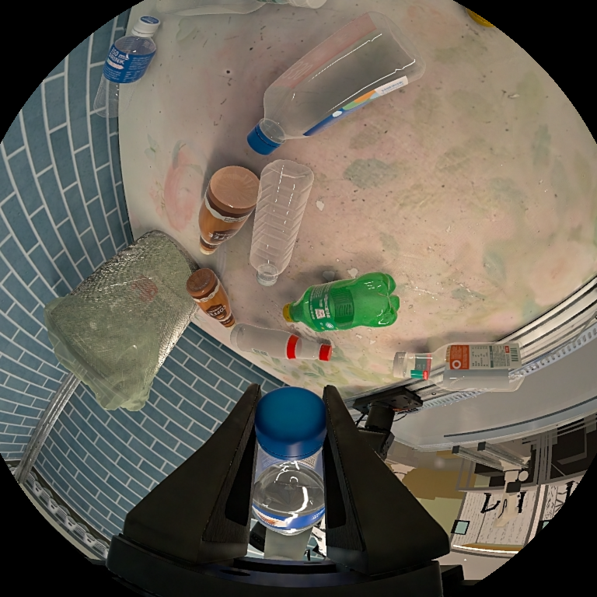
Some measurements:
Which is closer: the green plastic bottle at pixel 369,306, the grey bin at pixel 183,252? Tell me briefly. Going with the green plastic bottle.
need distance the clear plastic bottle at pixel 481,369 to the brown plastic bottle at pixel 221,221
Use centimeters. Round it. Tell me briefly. Estimated: 36 centimetres.
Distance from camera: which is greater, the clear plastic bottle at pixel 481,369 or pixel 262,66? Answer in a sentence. The clear plastic bottle at pixel 481,369, it's more distant.
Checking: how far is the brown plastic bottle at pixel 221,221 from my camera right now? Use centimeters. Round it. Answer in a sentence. I'd estimate 23 centimetres.
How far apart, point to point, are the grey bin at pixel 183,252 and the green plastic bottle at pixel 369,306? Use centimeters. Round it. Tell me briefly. Close to 35 centimetres.
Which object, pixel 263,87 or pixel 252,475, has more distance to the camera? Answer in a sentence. Pixel 263,87, it's more distant.
